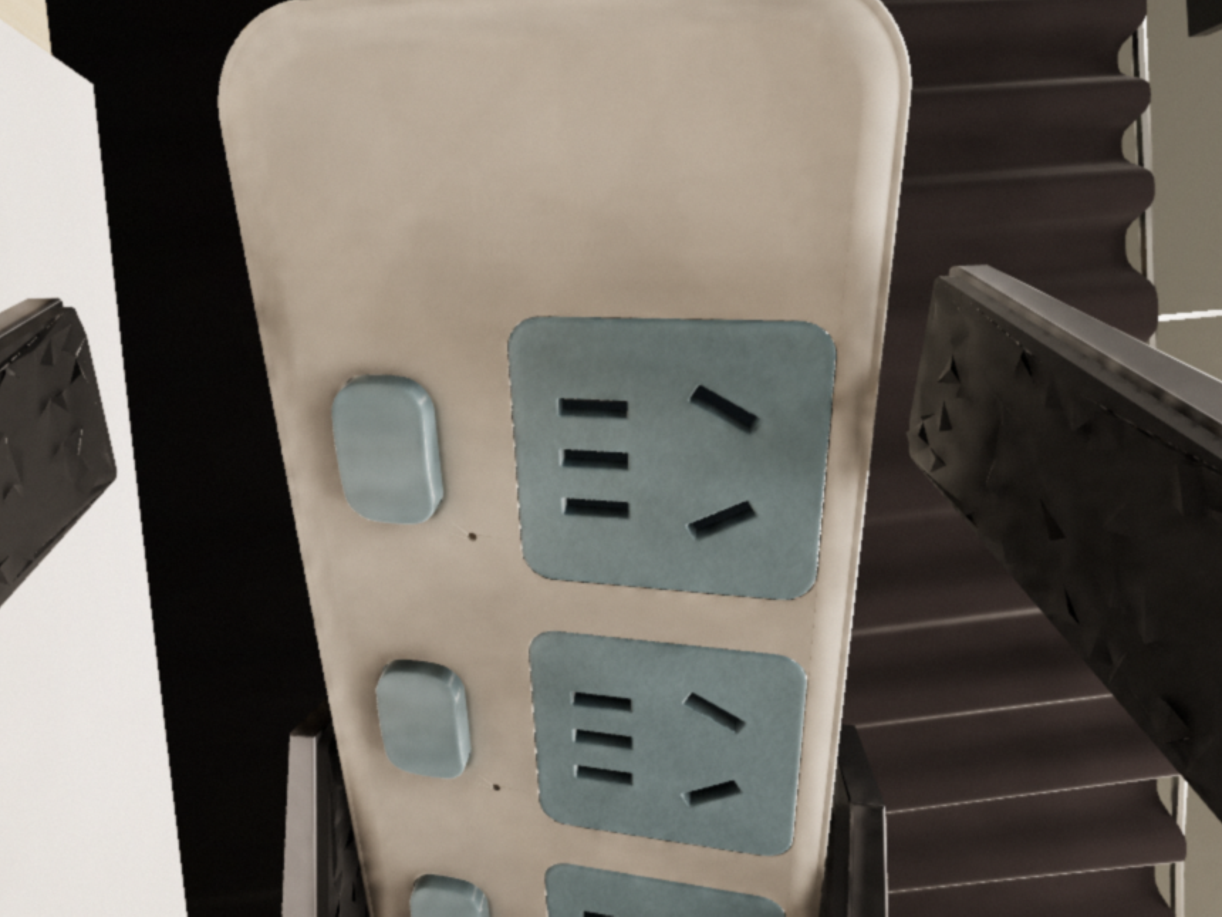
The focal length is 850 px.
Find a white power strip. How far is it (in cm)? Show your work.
Location: (525, 498)
Edges: (267, 371), (879, 371)
Span in the image = 879 − 267 = 612 px
Real span ≈ 6.8 cm
Depth = focal length × real span / span in the image = 850 × 6.8 / 612 = 9.4 cm
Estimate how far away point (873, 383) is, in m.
0.085
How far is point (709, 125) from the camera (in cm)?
7.9
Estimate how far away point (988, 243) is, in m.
1.557
